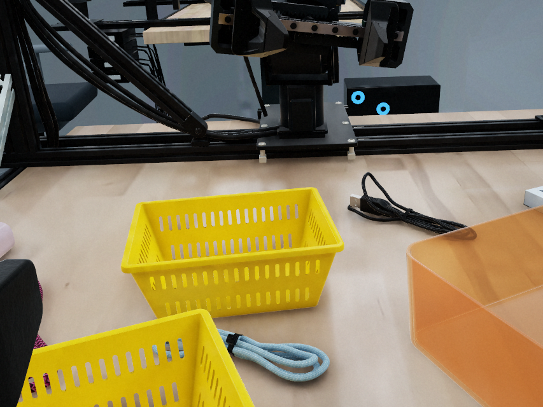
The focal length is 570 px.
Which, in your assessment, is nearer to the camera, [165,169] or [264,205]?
[264,205]

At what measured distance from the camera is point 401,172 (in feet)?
2.224

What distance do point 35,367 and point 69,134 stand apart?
0.645m

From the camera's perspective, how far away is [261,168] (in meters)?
0.710

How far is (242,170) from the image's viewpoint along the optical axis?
0.709 m

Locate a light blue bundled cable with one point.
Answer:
[251, 351]

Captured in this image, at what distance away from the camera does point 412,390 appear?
0.344 meters

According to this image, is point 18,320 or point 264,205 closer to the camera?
point 18,320

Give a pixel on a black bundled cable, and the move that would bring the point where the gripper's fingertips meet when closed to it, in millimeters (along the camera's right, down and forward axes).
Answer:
(365, 205), offset (85, -13, 472)

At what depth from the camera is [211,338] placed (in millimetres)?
308

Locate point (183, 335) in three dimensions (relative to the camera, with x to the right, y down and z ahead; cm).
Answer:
(-5.0, 7.5, 32.8)

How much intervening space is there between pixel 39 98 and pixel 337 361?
56.0 cm

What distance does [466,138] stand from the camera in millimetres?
725

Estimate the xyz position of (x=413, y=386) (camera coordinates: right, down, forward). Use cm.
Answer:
(8.6, 11.2, 34.7)

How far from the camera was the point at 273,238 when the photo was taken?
1.758 feet

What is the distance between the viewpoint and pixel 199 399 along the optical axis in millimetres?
325

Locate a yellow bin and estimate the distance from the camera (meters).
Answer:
[223,286], 0.405 meters

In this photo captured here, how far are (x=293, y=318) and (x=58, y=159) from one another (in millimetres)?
468

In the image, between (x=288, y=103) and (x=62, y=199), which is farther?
(x=288, y=103)

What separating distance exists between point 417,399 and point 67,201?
45.2 cm
